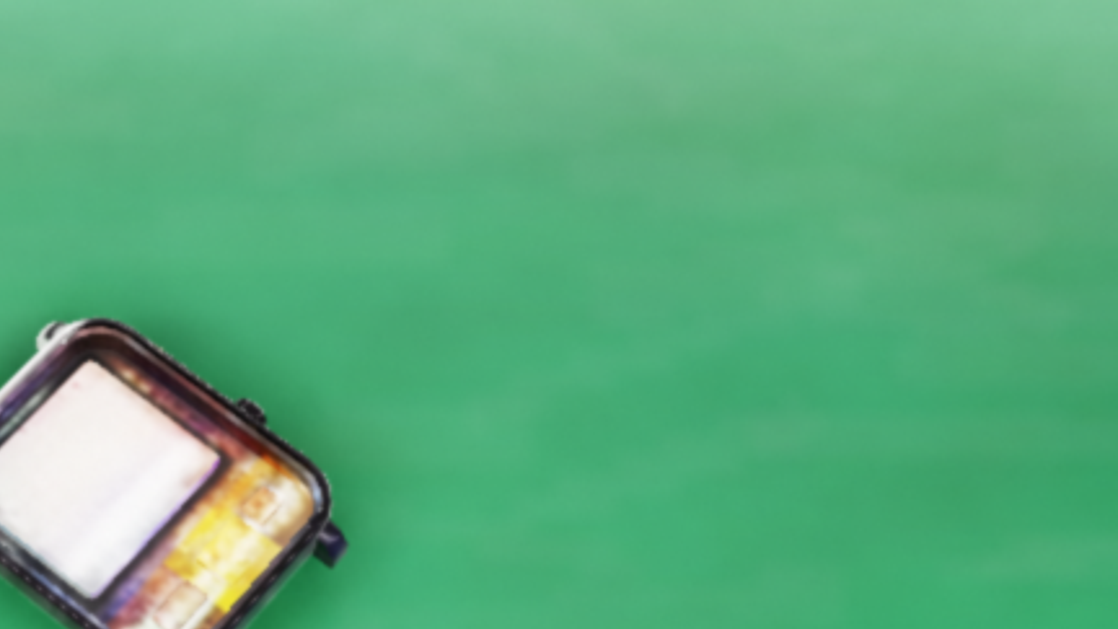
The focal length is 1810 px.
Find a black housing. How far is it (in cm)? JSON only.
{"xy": [109, 531], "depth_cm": 23.6}
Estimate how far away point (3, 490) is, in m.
0.237
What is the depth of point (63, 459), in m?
0.239
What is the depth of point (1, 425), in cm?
24.3
